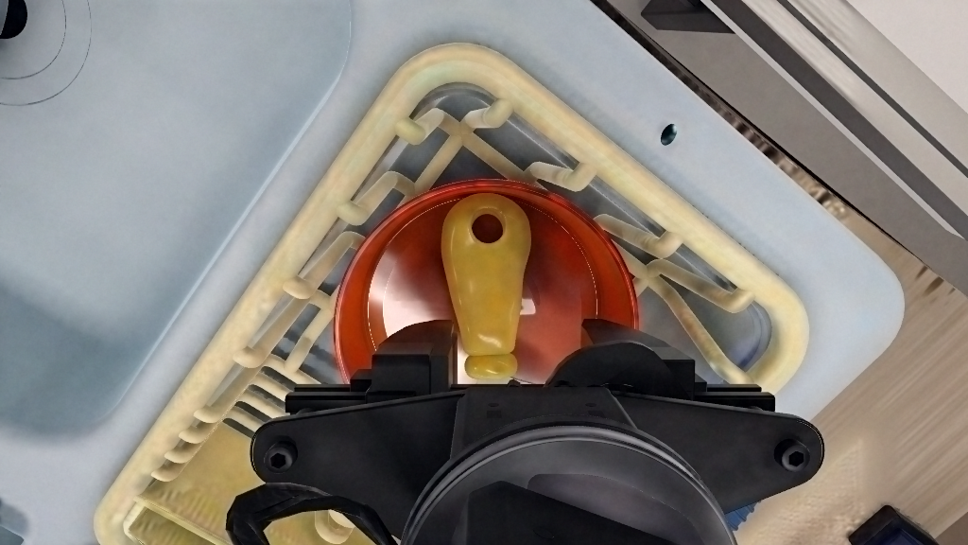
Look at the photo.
With a tolerance of 5 centimetres, is the gripper pointed at the pale yellow dish rack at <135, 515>? Return a boolean.
False
Does the end effector have to travel left to line up with the yellow-handled knife? Return a boolean.
True
Say how the jaws should travel, in their own frame, to arrive at the spot at <385, 329>. Measure in centimeters.
Shift 4.2 centimetres left, 0.3 centimetres up and 3.7 centimetres forward.
how much do we translate the arm in the plane at right angles to the fingers to target the spot at <2, 19>
Measure in centimeters.
Go 15.7 centimetres left and 10.0 centimetres up.
The spot at <199, 42>, left or right of the fingertips, and how much? Measure in centimeters.
Should be 10.0 centimetres left.
What is the depth gap between the gripper fingertips and the yellow-handled knife, along the approach direction only? Measure in centimeters.
Approx. 1.7 centimetres.
From the camera's perspective on the wrist, up or down to point at the yellow-handled knife?
Head up to aim at the yellow-handled knife.
